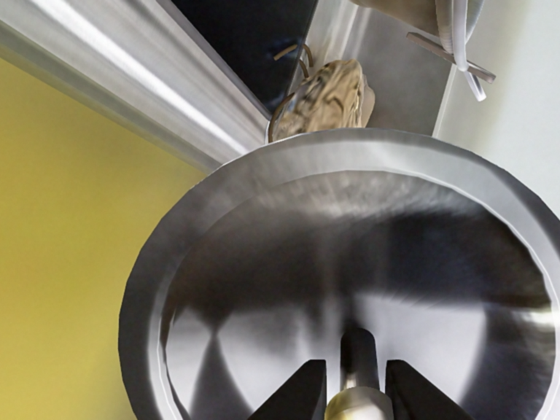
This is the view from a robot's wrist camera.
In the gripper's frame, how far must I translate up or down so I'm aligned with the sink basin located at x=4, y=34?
Move 5.8 centimetres up.
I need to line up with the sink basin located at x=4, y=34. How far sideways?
About 11.2 centimetres to the left, I think.
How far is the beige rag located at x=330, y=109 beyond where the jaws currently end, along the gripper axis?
Close to 32.2 centimetres.
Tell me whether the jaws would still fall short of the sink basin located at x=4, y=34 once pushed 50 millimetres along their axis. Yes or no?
yes
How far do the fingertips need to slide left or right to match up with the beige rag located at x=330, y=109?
Around 1.3 centimetres to the left.
